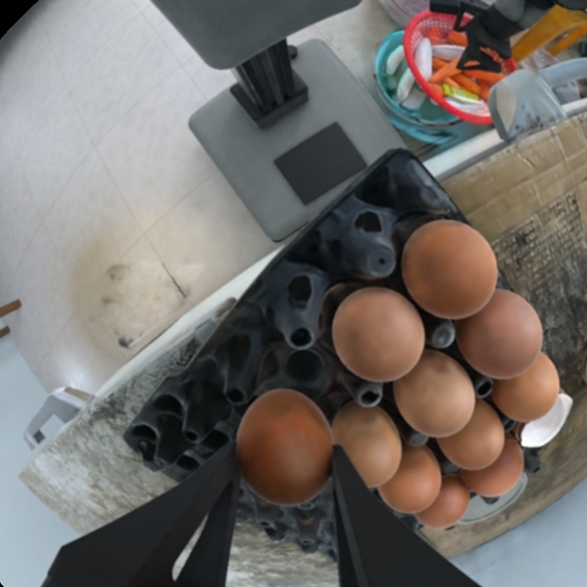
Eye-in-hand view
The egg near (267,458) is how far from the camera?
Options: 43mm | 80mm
80mm
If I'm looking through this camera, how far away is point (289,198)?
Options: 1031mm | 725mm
725mm
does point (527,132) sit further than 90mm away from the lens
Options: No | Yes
Yes
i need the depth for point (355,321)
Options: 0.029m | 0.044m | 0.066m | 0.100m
0.100m
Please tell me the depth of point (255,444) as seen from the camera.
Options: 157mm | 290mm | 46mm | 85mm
85mm
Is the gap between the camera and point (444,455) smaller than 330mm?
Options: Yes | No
Yes
